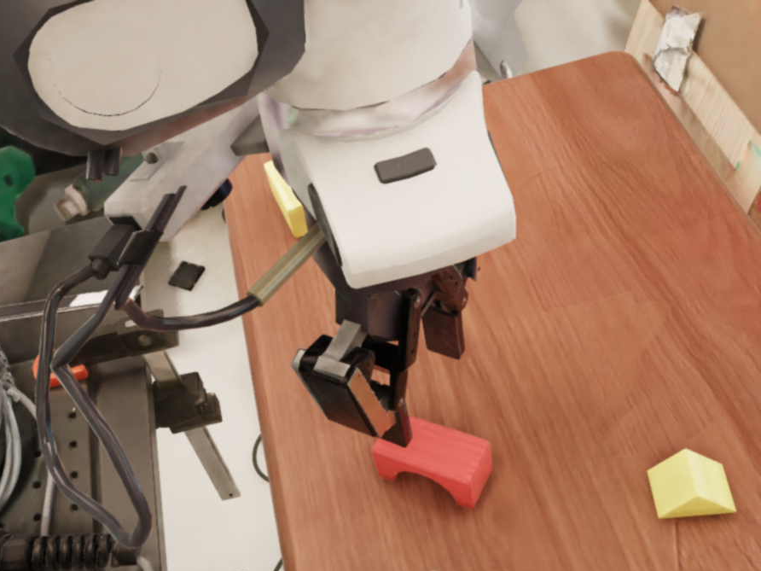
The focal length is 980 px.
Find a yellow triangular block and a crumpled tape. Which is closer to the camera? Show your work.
Yellow triangular block: pixel (672, 489), depth ≈ 52.1 cm
Crumpled tape: pixel (668, 43), depth ≈ 74.7 cm
Comparison: 52.1 < 74.7
Closer: yellow triangular block
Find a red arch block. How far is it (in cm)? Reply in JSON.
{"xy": [457, 474], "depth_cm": 52.9}
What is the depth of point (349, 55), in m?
0.332
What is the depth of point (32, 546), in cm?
59.8
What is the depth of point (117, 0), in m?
0.280
